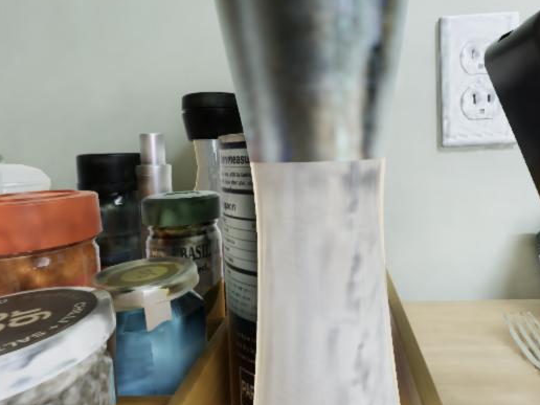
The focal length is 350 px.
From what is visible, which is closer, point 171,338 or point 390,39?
point 390,39

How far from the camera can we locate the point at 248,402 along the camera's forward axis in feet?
0.576

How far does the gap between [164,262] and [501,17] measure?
322 mm

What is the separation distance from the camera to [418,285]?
1.053ft

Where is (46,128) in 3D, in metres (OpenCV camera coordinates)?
(-0.205, -0.074, 0.372)

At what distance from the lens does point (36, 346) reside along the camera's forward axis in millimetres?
98

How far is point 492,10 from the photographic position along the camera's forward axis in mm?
269

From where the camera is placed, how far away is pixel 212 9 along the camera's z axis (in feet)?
1.053

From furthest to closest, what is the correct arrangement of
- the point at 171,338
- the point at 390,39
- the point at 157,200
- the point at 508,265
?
the point at 508,265 > the point at 157,200 > the point at 171,338 > the point at 390,39

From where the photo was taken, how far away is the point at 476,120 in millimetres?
281

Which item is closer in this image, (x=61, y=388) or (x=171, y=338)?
(x=61, y=388)

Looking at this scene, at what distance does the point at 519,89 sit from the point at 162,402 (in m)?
0.162

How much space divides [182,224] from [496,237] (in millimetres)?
270

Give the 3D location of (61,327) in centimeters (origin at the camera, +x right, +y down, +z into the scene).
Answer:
(-5.3, 3.2, 10.8)

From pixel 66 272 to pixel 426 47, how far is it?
30.4cm

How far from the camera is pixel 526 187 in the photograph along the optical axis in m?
0.286

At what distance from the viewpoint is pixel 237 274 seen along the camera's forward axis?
17.1 centimetres

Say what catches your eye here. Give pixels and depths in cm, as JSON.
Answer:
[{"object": "salt grinder", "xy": [317, 403], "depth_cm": 10.4}]
